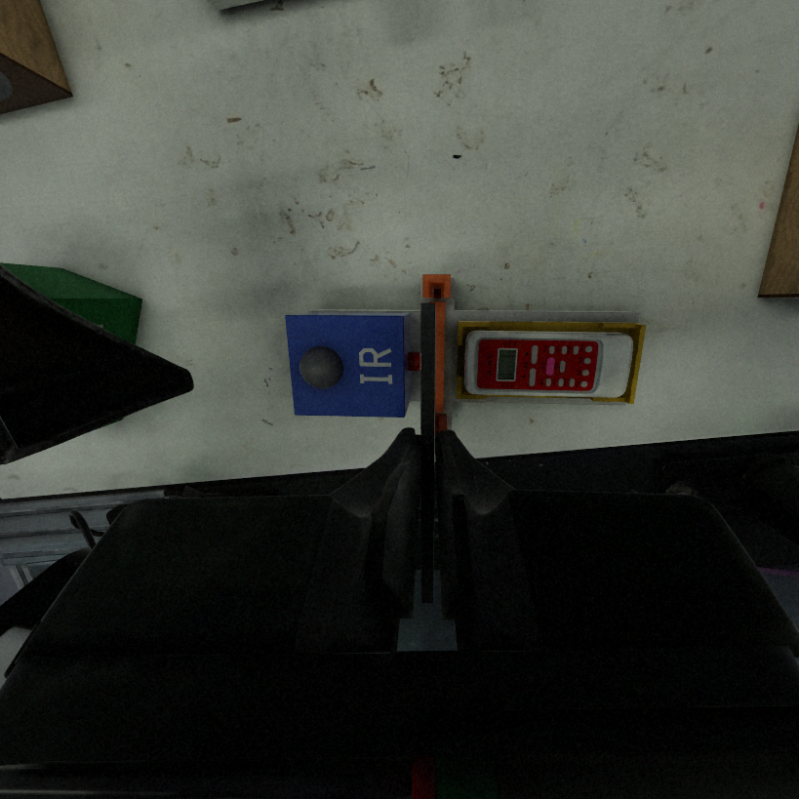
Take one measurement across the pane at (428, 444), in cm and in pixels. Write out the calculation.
Real size ~ 11.9 cm
Endpoints: (428, 303), (428, 602)
Size in pixels = 602 - 303 = 299 px
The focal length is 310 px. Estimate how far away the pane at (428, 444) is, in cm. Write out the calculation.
Depth = focal length * real size / size in pixels = 310 * 11.9 / 299 = 12.3 cm
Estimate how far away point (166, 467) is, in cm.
36.0
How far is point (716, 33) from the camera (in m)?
0.248
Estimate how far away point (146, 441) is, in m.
0.354
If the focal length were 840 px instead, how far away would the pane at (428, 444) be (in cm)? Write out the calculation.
Depth = focal length * real size / size in pixels = 840 * 11.9 / 299 = 33.4 cm
